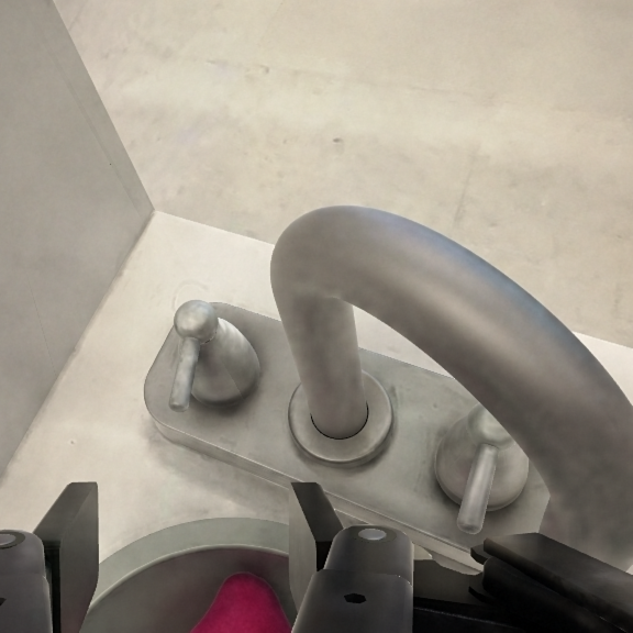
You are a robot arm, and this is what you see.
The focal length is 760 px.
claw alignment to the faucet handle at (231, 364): right: 10 mm, up: 21 mm
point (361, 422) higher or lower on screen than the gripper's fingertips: higher
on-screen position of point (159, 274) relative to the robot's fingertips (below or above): above
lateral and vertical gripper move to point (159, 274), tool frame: left: 20 mm, up: 53 mm
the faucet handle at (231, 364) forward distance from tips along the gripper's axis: 113 mm
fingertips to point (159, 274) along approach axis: 188 mm
